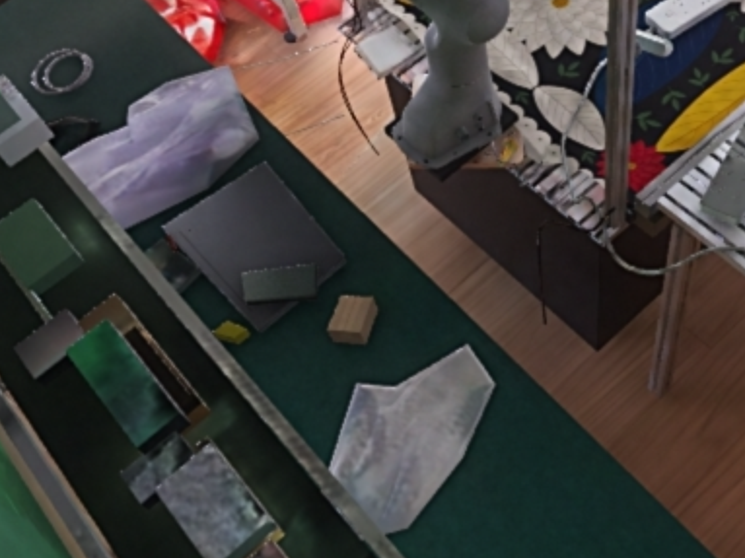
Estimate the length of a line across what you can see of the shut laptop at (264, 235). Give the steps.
Actual size ≈ 21.9 cm
Edges: (212, 280), (301, 205)
Size in pixels = √((301 - 212)² + (280 - 205)²) = 116 px
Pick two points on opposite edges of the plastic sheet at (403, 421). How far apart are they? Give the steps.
Actual size ≈ 22.1 cm
Edges: (356, 384), (456, 463)
Size in pixels = √((456 - 356)² + (463 - 384)²) = 127 px
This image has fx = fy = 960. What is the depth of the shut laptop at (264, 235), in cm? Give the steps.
Distance = focal length × actual size / size in pixels = 960 × 21.9 / 116 = 181.2 cm
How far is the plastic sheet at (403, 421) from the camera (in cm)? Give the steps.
Distance = focal length × actual size / size in pixels = 960 × 22.1 / 127 = 167.1 cm
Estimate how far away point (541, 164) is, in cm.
182.9
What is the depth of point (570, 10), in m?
2.028
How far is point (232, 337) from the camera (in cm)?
170.1
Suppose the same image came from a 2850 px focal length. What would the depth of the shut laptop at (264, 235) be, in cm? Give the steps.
Distance = focal length × actual size / size in pixels = 2850 × 21.9 / 116 = 538.1 cm
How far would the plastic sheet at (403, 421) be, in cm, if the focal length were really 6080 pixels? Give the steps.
Distance = focal length × actual size / size in pixels = 6080 × 22.1 / 127 = 1058.0 cm
